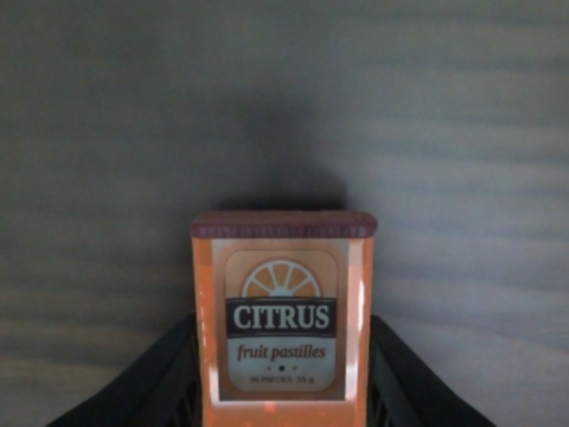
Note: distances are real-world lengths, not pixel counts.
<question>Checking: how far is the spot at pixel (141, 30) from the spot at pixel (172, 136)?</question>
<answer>2.5 cm</answer>
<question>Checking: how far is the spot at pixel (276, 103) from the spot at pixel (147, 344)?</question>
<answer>7.4 cm</answer>
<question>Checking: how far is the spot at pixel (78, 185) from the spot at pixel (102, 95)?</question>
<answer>2.3 cm</answer>
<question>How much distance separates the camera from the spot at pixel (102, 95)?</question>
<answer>9.7 cm</answer>
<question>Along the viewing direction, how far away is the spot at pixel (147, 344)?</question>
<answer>11.3 cm</answer>
